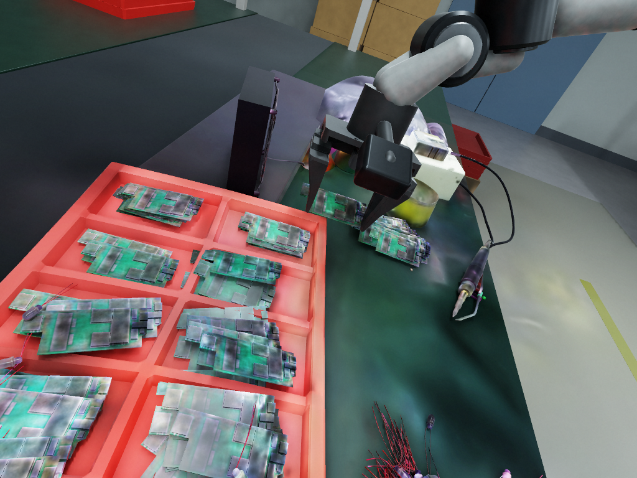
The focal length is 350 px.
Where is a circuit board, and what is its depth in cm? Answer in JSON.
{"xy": [242, 363], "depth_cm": 28.5}
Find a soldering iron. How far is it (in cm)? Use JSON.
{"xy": [474, 271], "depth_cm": 49.4}
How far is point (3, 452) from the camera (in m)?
0.210
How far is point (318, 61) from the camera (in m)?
1.207
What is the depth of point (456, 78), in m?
0.308
